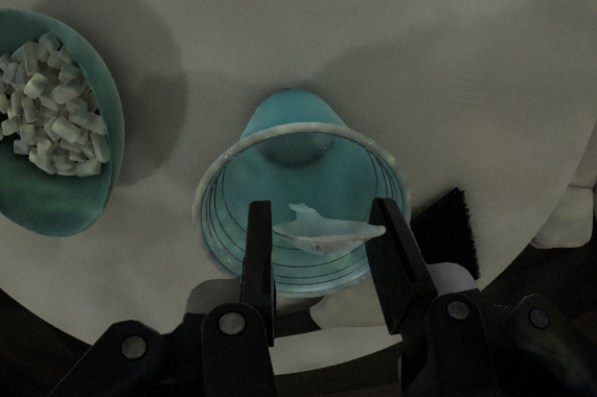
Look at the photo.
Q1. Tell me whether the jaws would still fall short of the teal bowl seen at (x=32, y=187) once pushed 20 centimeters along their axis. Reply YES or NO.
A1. NO

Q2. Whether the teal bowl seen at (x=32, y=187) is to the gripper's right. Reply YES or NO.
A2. NO

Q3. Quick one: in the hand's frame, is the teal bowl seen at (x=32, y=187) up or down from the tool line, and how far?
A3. 7.2 centimeters down

